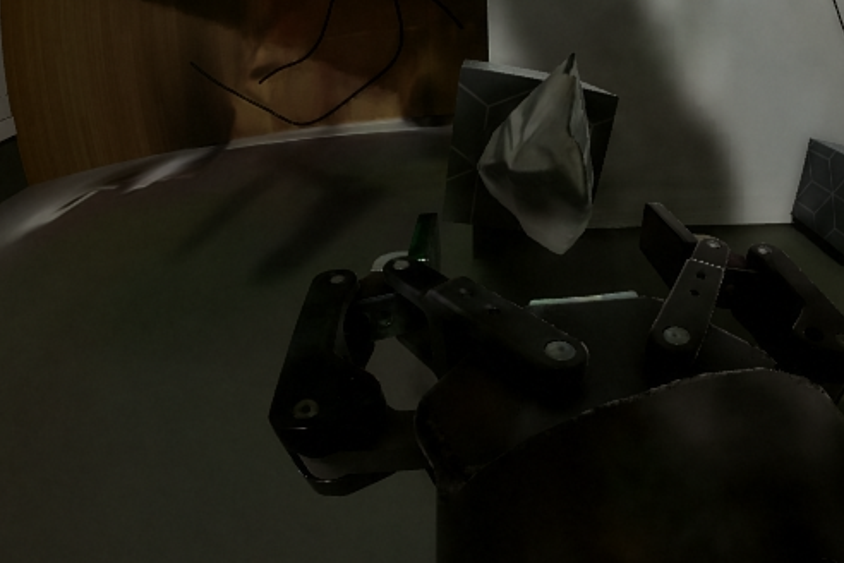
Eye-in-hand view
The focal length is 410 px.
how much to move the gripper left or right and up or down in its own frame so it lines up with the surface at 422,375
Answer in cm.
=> 6.5 cm to the left, 14.0 cm down.
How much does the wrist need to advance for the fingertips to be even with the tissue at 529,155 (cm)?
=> About 6.3 cm.
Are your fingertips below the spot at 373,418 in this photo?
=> Nope.
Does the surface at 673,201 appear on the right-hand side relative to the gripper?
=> Yep.
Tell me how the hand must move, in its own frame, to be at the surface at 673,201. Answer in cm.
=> 21.3 cm to the right, 9.4 cm down, 24.9 cm forward.
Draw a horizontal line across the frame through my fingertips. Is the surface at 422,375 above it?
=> Nope.
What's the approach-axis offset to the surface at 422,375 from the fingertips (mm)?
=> About 43 mm.
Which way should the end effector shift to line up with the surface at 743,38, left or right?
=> Right.
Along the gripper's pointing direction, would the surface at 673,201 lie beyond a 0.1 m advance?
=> Yep.
